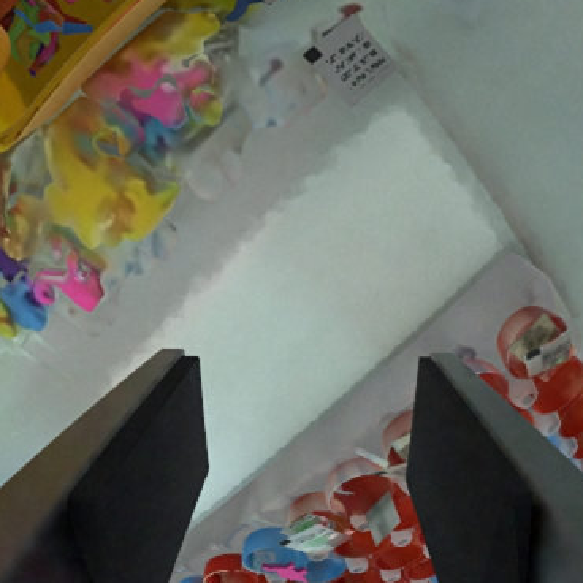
Range to the point at 19,15?
=> 91 mm
From where this photo was taken, how far away is the point at 434,406?
=> 58 mm
Which is farther from the spot the photo was taken from, the point at 230,21 or the point at 278,487?
=> the point at 278,487
Which one is farther, camera-wise: the point at 566,350 or the point at 83,8?
=> the point at 566,350
The point at 59,5 is how far from the camera?
=> 104 mm
